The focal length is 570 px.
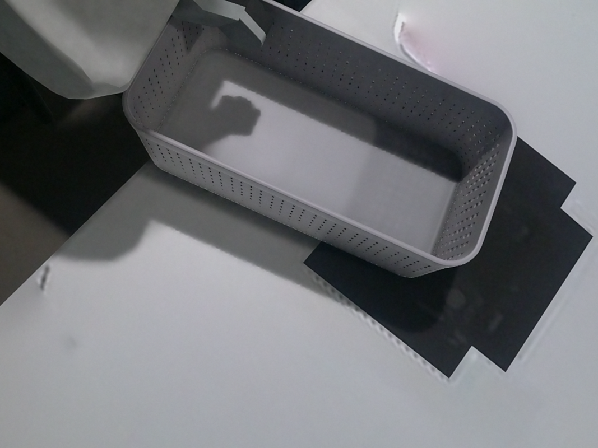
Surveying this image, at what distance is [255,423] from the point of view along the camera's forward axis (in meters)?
0.27

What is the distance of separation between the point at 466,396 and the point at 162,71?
0.723 feet

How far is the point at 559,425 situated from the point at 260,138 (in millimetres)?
215

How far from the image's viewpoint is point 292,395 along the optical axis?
27.6cm

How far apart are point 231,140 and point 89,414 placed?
0.15 m

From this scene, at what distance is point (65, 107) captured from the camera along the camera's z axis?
1.08 metres

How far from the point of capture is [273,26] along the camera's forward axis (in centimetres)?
28.3

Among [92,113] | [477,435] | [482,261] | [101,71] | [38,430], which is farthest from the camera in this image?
[92,113]

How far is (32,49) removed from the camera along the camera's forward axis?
0.19 metres

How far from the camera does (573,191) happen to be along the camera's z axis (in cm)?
32.4

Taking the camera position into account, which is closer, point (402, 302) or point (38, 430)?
point (38, 430)

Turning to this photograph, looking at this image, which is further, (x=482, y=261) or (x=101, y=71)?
(x=482, y=261)

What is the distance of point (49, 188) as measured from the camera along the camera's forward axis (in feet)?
3.40

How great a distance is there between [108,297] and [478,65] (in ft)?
0.81

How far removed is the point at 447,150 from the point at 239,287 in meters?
0.14

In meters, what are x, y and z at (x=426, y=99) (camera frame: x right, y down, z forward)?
(0.064, -0.063, 0.286)

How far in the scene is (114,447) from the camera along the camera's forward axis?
10.25 inches

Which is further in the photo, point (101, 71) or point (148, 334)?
point (148, 334)

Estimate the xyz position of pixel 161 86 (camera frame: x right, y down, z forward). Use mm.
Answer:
(-68, -68, 281)

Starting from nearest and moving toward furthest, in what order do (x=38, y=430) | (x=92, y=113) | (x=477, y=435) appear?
(x=38, y=430) < (x=477, y=435) < (x=92, y=113)

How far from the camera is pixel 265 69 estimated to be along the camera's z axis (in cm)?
31.7

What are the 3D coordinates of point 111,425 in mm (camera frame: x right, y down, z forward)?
(-86, 93, 263)

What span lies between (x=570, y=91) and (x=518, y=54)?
0.127 feet
